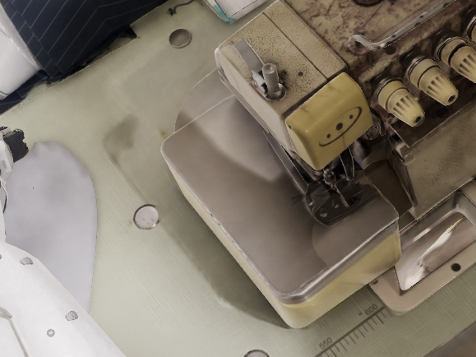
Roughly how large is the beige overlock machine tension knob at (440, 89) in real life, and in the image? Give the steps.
Actual span ~ 3.1 cm
Edges: (424, 73), (452, 101)
Span in the image = sqrt((452 - 424)**2 + (101 - 73)**2) = 40 px
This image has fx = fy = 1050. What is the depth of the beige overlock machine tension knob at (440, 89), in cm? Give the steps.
Depth = focal length * actual span / span in the image = 1050 * 3.1 / 40 = 81.4 cm
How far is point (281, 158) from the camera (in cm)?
88.8
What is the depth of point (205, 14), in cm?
110.1
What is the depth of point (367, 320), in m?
0.913
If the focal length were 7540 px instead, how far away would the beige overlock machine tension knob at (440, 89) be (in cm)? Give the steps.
Depth = focal length * actual span / span in the image = 7540 * 3.1 / 40 = 584.4 cm
